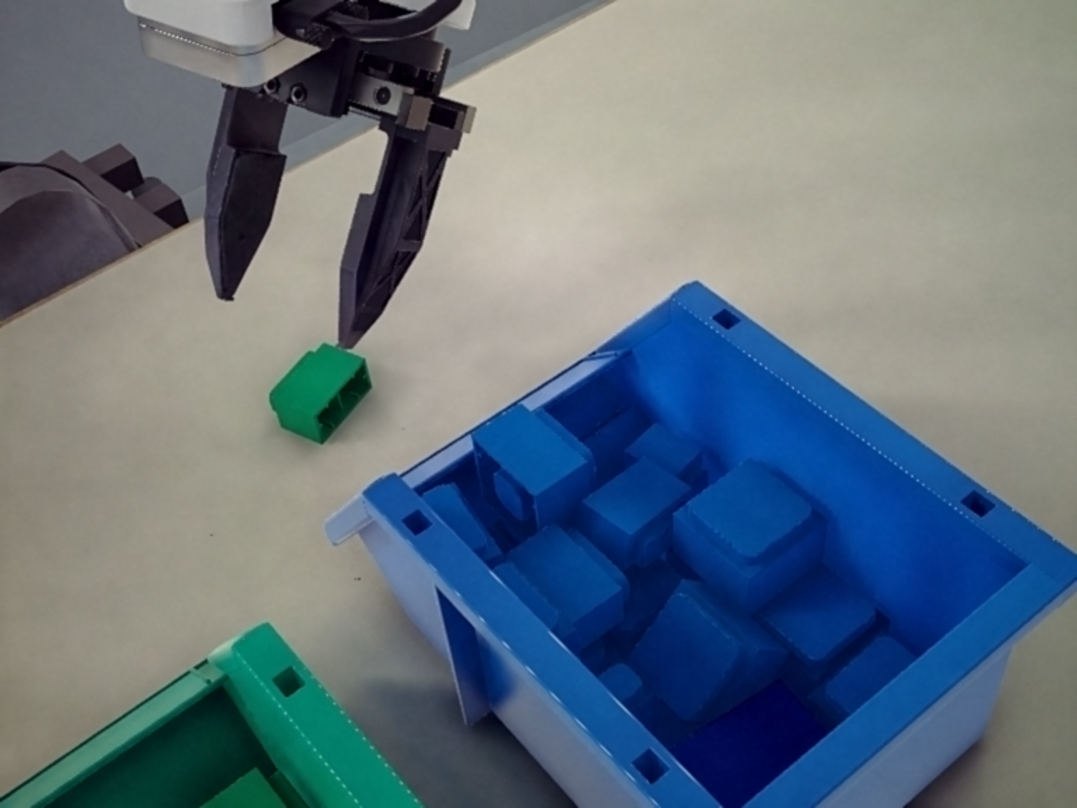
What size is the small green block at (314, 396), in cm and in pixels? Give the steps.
Actual size ≈ 3.6 cm
Edge pixels: (286, 430), (352, 353)
Size in the image = √((352 - 286)² + (430 - 353)²) = 101 px
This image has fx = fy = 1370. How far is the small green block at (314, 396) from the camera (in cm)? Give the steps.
Depth = focal length · actual size / size in the image = 1370 · 3.6 / 101 = 48.8 cm
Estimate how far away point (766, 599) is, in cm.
38.8
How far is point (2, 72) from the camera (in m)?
2.06
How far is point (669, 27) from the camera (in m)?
0.64
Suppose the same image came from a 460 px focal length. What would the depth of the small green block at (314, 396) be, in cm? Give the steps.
Depth = focal length · actual size / size in the image = 460 · 3.6 / 101 = 16.4 cm
